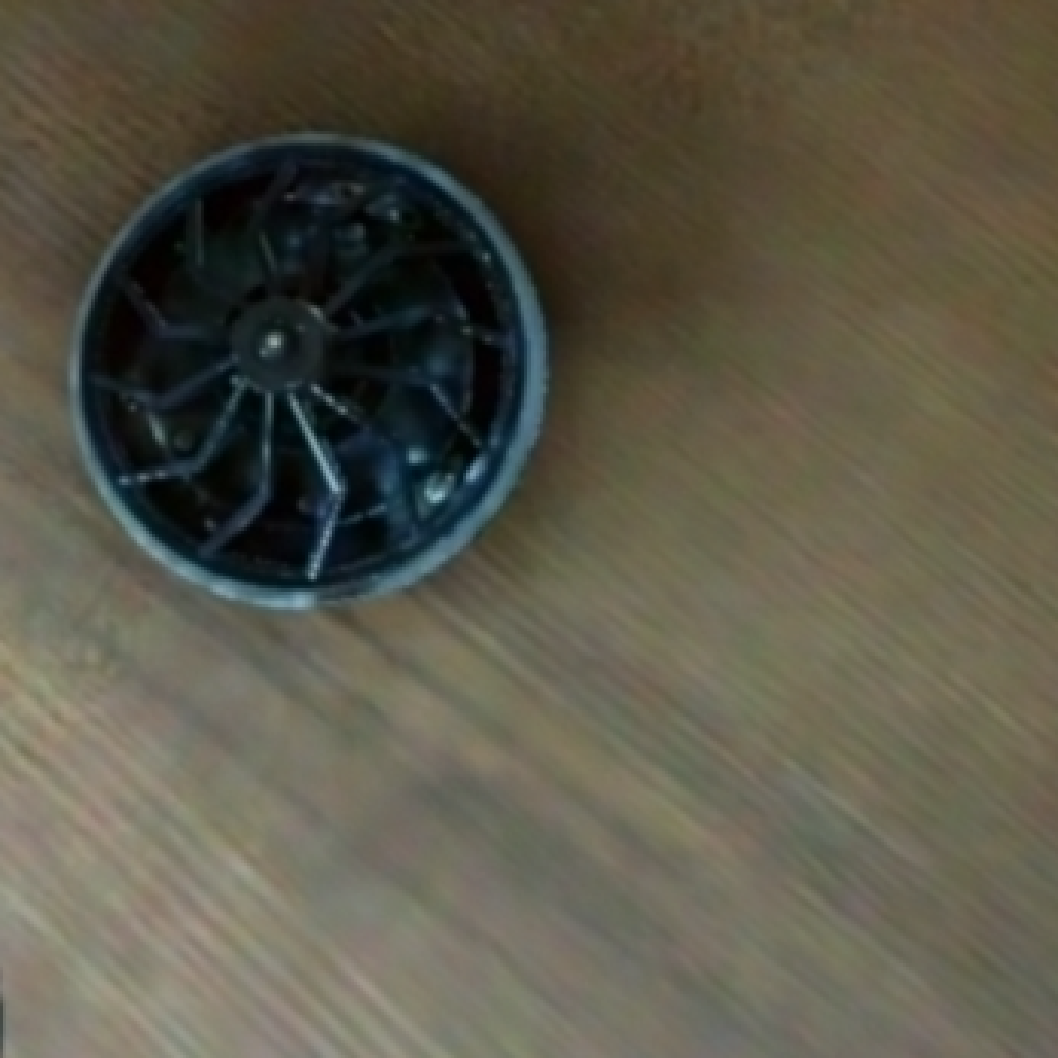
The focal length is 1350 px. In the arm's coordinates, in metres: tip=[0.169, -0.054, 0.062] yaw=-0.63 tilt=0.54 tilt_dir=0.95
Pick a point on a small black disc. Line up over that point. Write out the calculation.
Small black disc: pixel (303, 397)
Where the gripper would land: (578, 782)
Error right in the picture ≈ -0.029 m
Error up in the picture ≈ 0.041 m
Picture right, in the arm's axes = (cos(yaw), sin(yaw)) = (cos(-0.63), sin(-0.63)) = (0.808, -0.589)
Picture up, in the arm's axes = (-sin(yaw), cos(yaw)) = (0.589, 0.808)
Move = error right · picture right + error up · picture up = -0.029 · (0.808, -0.589) + 0.041 · (0.589, 0.808) = (0.001, 0.050) m
New position = tip + move = (0.169, -0.054) + (0.001, 0.050) = (0.170, -0.004) m
Distance to move = √(0.001² + 0.050²) = 0.050 m
Lined up to begin with (within 0.02 m)? 0.050 ≥ 0.02, so no
